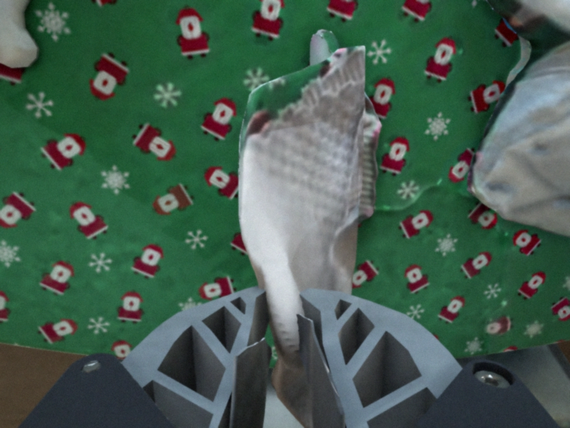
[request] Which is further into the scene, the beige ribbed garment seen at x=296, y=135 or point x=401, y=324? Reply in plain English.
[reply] Of the beige ribbed garment seen at x=296, y=135 and point x=401, y=324, the camera is farther from the beige ribbed garment seen at x=296, y=135.
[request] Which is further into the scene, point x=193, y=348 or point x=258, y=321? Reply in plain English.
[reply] Of point x=193, y=348 and point x=258, y=321, the camera is farther from point x=258, y=321.
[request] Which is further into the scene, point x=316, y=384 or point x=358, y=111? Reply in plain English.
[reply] Of point x=316, y=384 and point x=358, y=111, the camera is farther from point x=358, y=111.
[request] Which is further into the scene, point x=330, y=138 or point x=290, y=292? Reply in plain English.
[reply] Of point x=330, y=138 and point x=290, y=292, the camera is farther from point x=330, y=138.
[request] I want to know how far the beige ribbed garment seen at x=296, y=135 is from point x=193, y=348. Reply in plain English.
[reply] From the beige ribbed garment seen at x=296, y=135 to point x=193, y=348 it is 8.8 cm.
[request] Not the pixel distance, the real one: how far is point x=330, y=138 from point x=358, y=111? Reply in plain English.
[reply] As the crow flies, point x=330, y=138 to point x=358, y=111 is 2.0 cm.
